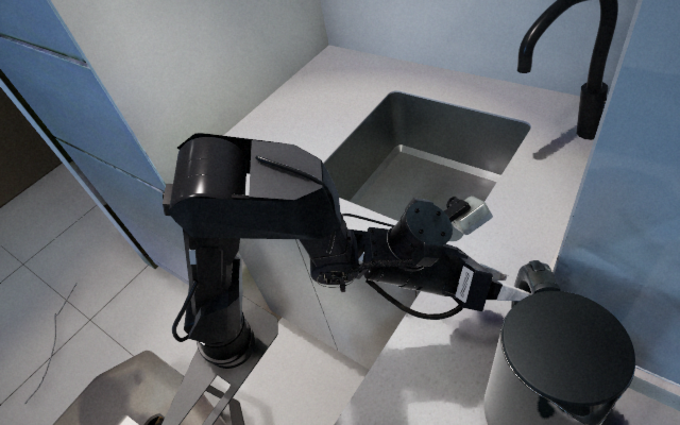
The electric kettle seen at 557,363 is at a depth of 47.7 centimeters.
Along the camera's viewing axis, pixel 204,409 is 134.2 centimeters out.
The distance between the lens and pixel 583,149 is 98.3 centimeters.
The front-to-back separation from pixel 568,22 back to pixel 47,366 is 83.5 centimeters.
